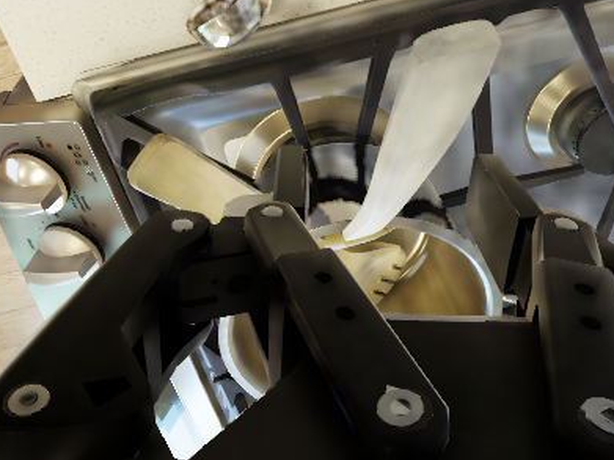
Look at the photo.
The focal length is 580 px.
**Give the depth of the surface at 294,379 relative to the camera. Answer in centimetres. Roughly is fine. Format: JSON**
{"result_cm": 9}

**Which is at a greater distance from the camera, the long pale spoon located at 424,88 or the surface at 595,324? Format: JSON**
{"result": "long pale spoon located at 424,88"}

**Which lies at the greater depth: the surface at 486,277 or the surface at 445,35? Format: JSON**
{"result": "surface at 486,277"}

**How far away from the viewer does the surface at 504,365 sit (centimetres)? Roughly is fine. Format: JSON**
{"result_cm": 10}

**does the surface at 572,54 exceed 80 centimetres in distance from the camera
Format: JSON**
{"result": false}

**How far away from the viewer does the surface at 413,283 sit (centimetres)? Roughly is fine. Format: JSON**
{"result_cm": 46}

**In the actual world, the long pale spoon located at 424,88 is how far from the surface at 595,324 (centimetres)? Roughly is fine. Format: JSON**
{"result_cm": 6}

